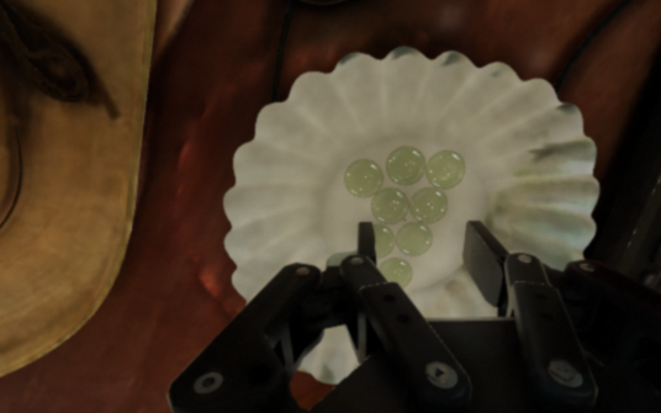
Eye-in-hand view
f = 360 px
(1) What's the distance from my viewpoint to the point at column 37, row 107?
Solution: 0.153 m
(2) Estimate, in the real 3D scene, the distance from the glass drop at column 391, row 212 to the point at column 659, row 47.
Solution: 0.141 m
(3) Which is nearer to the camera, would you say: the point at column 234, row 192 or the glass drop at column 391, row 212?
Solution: the point at column 234, row 192
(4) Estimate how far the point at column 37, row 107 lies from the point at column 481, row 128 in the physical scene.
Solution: 0.183 m
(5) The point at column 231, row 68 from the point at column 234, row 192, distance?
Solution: 0.064 m
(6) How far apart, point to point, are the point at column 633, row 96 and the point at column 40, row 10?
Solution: 0.249 m
